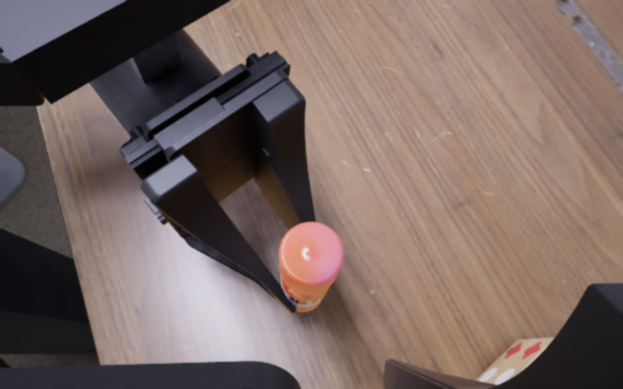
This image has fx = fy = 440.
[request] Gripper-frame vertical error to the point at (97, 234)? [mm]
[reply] down: 47
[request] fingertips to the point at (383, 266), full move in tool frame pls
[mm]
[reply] right: 66, then down: 67, then forward: 147
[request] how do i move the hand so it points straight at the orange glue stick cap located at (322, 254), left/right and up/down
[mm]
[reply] right: 14, then up: 22
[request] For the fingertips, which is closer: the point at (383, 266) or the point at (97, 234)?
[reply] point at (383, 266)
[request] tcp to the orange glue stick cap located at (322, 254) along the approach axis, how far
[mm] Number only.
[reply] 40
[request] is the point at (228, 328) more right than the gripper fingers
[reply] No
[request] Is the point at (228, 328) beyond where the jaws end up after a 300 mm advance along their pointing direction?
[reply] No
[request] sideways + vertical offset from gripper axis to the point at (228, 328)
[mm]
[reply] left: 45, then down: 93
